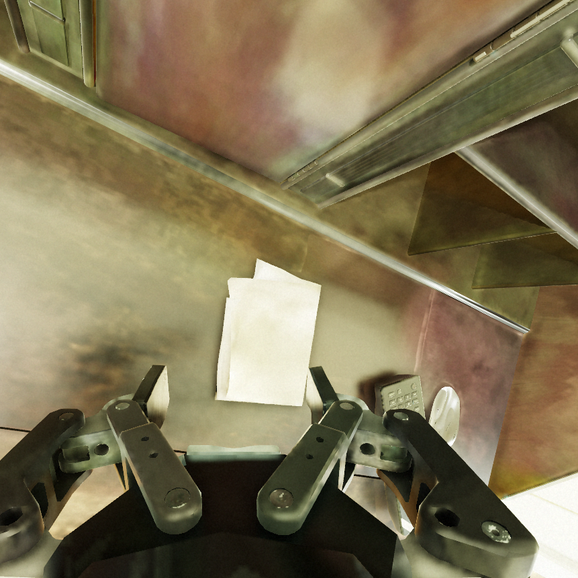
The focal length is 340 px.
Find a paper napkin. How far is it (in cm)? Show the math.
Pixel: (282, 342)
Endpoints: (260, 402), (276, 266)
Size in pixels = √((276 − 260)² + (402 − 266)²) = 137 px
True size ≈ 12.0 cm
Depth = focal length × true size ÷ size in pixels = 340 × 12.0 ÷ 137 = 29.8 cm
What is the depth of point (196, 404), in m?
0.28
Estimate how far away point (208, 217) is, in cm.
27.8
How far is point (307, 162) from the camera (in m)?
0.25
